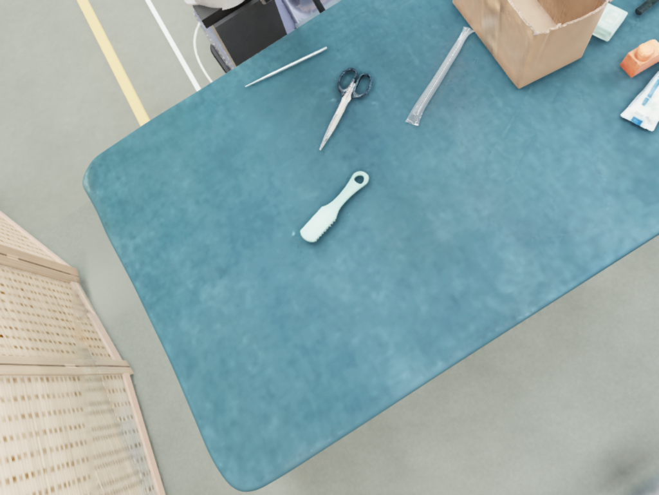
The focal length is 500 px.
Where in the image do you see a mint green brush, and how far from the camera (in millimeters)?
(314, 228), 867 millimeters

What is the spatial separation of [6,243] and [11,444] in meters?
0.70

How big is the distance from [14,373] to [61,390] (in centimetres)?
16.1

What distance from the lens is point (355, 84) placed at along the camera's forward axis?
940mm

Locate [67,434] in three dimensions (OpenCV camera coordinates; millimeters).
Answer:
(-642, 459, 1224)

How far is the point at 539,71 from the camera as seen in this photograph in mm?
864

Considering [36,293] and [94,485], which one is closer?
[94,485]

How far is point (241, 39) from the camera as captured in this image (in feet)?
3.62

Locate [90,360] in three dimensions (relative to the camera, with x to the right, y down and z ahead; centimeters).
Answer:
(-69.5, 32.8, 144.9)

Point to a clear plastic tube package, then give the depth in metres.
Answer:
(431, 90), 0.910 metres

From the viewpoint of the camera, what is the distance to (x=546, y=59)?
0.83 metres

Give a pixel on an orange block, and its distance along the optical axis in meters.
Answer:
[647, 57], 0.821 meters

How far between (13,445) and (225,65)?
1.24 m

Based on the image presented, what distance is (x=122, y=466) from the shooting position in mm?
1374

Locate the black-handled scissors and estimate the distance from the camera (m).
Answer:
[340, 109], 0.936 m

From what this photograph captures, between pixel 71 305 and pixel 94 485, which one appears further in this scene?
pixel 71 305

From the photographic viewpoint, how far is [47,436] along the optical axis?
115.9 cm

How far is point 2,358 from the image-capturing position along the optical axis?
1135mm

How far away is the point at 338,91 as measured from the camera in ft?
3.11

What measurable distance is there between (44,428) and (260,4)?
1071 mm

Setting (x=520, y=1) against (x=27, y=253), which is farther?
(x=27, y=253)
